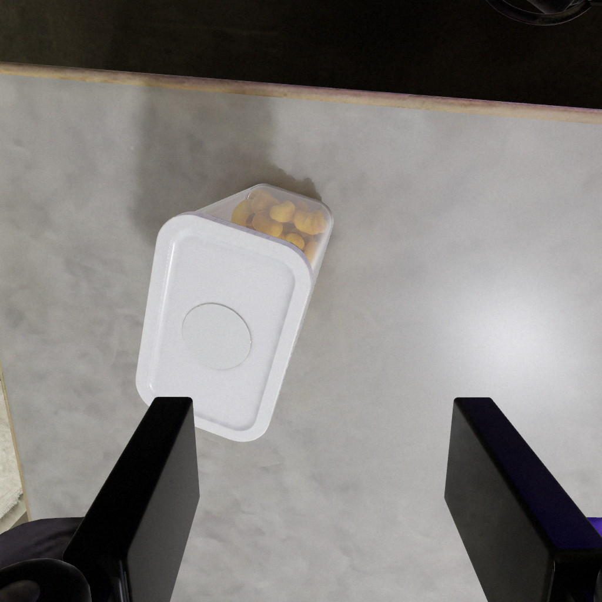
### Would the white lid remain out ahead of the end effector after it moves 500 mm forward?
No.

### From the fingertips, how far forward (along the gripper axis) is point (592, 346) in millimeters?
338 mm.

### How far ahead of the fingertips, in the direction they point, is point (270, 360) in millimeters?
231 mm.

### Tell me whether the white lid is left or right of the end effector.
Left.

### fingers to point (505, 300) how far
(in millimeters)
403 mm.

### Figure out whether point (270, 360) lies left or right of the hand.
Left.

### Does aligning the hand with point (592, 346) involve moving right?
Yes.

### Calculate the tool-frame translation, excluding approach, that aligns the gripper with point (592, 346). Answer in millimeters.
Right: 261 mm / down: 119 mm.

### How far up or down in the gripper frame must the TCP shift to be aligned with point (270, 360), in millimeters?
Down: 86 mm.

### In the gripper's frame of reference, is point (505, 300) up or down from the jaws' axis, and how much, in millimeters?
Down: 79 mm.

